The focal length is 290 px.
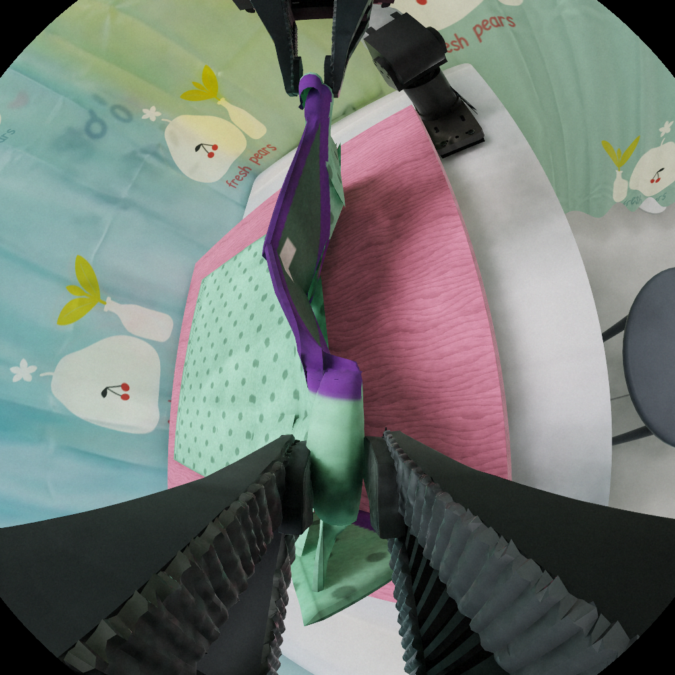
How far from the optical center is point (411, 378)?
7.08 inches

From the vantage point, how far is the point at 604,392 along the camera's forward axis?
0.156 metres

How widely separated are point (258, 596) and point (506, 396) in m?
0.229

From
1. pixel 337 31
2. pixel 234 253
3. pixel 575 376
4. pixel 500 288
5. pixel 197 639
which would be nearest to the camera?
pixel 197 639

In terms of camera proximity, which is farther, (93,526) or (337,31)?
(337,31)

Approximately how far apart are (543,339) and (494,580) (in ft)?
0.793

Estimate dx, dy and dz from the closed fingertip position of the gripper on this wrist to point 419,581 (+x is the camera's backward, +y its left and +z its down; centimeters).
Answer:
(3.5, -1.3, 1.1)

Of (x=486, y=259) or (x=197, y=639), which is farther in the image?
(x=486, y=259)

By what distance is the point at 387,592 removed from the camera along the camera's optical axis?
5.53 inches

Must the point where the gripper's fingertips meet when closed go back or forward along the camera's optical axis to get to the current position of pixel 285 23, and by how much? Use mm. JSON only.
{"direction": "forward", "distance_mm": 17}

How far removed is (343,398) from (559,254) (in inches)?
10.03

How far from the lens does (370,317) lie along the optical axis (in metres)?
0.214

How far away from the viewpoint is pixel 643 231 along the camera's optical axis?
0.571 meters

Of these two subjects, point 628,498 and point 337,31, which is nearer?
point 337,31

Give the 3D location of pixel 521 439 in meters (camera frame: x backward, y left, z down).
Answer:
(-0.192, -0.146, 0.081)

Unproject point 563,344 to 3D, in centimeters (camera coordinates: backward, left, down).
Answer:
(-18.8, -18.2, 0.6)

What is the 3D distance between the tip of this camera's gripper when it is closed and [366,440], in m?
0.010

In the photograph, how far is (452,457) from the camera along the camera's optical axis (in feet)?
0.487

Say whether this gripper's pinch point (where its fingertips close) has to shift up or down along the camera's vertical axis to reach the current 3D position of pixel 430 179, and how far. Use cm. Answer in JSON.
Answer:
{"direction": "up", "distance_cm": 16.1}

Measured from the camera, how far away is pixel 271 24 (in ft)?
0.290

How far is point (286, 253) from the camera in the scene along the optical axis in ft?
0.491

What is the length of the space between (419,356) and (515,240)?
167 mm

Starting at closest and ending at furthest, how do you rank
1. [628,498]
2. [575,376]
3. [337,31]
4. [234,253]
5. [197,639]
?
[197,639] < [337,31] < [575,376] < [234,253] < [628,498]

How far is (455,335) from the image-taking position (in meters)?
0.168

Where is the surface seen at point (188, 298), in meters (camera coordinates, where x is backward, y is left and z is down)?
(-0.503, 0.282, -0.073)

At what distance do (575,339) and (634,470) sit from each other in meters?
0.830

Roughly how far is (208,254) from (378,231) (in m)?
0.386
